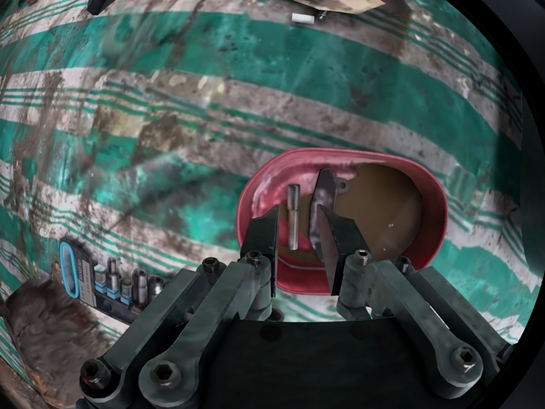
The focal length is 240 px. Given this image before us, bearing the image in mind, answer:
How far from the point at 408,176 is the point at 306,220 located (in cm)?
11.2

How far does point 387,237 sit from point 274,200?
0.120 metres

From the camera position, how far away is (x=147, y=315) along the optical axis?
0.042 metres

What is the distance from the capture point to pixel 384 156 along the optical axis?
0.177 metres

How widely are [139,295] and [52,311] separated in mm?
163

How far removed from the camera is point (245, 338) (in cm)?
4.5

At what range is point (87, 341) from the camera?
236 mm

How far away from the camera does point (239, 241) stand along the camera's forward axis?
0.642 feet

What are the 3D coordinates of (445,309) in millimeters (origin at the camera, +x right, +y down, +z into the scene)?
(41, 25, 43)

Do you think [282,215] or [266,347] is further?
[282,215]

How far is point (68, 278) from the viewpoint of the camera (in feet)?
0.838

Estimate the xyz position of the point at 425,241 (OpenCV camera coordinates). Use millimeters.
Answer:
(156, 38, 209)

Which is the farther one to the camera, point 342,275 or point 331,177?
point 331,177

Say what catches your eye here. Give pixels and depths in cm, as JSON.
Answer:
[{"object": "stepped metal cylinder", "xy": [293, 242], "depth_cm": 22.2}]

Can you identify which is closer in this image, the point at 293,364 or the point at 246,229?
the point at 293,364

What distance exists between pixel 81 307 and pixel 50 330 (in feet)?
0.264

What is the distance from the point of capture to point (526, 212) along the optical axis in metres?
0.152

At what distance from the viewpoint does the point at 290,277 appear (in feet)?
0.730
